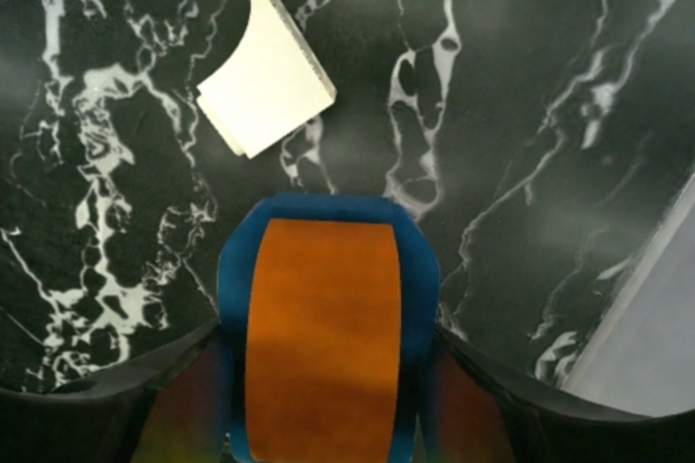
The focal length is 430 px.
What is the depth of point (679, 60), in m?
0.170
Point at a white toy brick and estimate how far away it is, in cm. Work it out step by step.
Location: (250, 83)
Edges: (201, 108), (304, 39)
Size in the image = √((304 − 201)² + (108 − 39)²) = 124 px
Real size ≈ 4.7 cm
Distance = focal length × real size ÷ size in the image = 430 × 4.7 ÷ 124 = 16.3 cm
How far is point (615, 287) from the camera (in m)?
0.213
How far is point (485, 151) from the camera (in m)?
0.190
